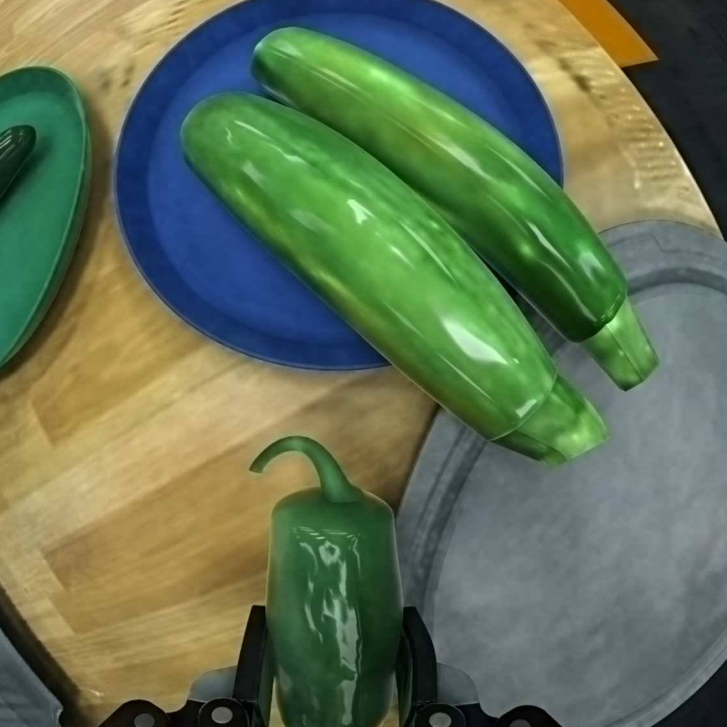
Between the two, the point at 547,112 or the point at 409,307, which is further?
the point at 547,112

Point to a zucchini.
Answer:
[558, 282]

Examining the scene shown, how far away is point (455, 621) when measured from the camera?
0.155 meters

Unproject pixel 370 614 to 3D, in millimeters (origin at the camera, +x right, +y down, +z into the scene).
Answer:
(3, 64, 89)

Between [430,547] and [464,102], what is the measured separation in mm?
192

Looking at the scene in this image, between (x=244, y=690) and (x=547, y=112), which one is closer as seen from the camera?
(x=244, y=690)

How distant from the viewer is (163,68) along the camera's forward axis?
0.419ft

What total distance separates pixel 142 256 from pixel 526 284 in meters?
0.133

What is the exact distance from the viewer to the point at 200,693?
73 millimetres

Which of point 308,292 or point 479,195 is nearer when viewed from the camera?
point 479,195

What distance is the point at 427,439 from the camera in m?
0.142

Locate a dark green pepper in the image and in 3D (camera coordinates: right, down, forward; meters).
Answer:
(323, 656), at (-0.009, 0.078, 0.087)

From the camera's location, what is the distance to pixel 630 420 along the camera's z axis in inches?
6.21

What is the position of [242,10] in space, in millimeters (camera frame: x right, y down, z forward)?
(-55, -165, 130)

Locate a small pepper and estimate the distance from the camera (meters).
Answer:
[8, 150], 0.117 meters

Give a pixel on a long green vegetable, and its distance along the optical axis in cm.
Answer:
[334, 181], 9.7 cm

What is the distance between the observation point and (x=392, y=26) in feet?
0.484

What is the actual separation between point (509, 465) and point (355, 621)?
0.094m

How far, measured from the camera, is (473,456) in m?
0.151

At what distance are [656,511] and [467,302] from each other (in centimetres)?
17.1

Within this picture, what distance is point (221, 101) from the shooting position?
109 mm
